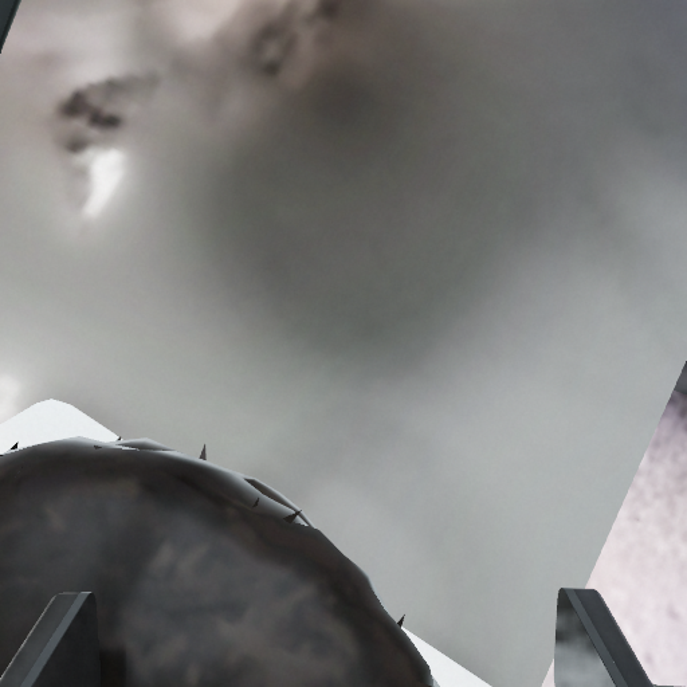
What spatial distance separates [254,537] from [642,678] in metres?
0.11

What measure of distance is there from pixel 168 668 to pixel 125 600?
19 millimetres

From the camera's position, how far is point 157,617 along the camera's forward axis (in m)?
0.20

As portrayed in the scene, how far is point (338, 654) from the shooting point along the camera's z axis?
198 millimetres

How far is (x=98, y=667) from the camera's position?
15.6 centimetres

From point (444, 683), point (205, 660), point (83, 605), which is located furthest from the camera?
point (444, 683)

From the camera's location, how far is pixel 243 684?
7.65 inches

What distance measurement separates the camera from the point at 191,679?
19.3 cm

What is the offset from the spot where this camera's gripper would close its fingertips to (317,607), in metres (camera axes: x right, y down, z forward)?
(-0.003, 0.012, 0.032)

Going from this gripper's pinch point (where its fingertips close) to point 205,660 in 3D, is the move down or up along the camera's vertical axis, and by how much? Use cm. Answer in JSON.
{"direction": "down", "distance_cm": 2.2}

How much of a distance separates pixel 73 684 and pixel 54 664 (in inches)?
0.46

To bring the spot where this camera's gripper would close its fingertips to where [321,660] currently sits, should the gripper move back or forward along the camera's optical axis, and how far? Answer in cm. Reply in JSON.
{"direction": "forward", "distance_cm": 2.9}

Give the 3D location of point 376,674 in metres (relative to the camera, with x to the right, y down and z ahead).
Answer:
(0.008, 0.080, 0.199)

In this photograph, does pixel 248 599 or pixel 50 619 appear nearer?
pixel 50 619

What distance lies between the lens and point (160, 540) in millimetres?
204

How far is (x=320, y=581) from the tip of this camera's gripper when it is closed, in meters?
0.04

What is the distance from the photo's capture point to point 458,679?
27.4 cm

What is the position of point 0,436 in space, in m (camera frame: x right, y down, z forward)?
(-0.120, 0.033, 0.287)

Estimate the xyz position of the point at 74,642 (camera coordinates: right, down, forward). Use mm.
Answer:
(-46, 52, 142)

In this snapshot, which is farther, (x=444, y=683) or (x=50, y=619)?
(x=444, y=683)

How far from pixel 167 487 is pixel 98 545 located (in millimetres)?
21

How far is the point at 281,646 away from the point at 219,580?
0.02m

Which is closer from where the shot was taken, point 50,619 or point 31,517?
point 50,619

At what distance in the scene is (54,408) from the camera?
290 millimetres

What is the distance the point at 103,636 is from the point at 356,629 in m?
0.06

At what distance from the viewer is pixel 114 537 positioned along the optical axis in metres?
0.20

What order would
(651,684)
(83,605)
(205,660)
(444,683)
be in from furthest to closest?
(444,683) → (205,660) → (83,605) → (651,684)
